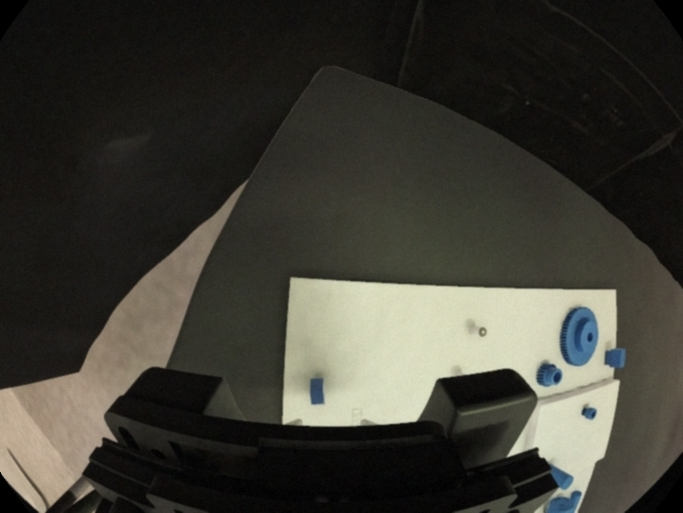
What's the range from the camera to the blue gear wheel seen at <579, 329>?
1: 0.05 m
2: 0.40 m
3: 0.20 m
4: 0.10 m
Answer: 3: 0.20 m
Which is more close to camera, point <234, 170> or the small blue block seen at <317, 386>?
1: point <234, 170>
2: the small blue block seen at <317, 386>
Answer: 2: the small blue block seen at <317, 386>
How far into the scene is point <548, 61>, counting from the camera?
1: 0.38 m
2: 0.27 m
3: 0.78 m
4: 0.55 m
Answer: 1: 0.38 m
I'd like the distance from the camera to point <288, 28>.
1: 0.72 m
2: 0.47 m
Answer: 2: 0.47 m
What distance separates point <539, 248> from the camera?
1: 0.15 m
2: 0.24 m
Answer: 2: 0.24 m
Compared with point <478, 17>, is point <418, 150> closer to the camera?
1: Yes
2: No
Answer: 1: Yes
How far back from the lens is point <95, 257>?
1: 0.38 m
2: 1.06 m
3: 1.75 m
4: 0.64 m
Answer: 4: 0.64 m
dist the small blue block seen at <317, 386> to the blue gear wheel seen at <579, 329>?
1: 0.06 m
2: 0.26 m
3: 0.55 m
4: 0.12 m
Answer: 2: 0.26 m
